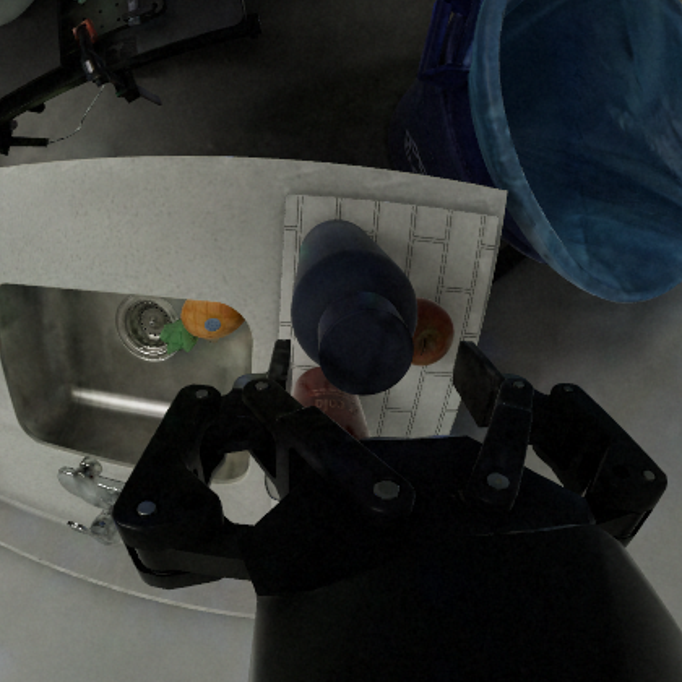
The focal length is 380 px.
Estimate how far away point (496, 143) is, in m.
0.359
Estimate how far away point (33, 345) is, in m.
0.538
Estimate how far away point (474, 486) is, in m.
0.070
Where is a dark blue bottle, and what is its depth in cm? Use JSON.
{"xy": [338, 270], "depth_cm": 18.9}
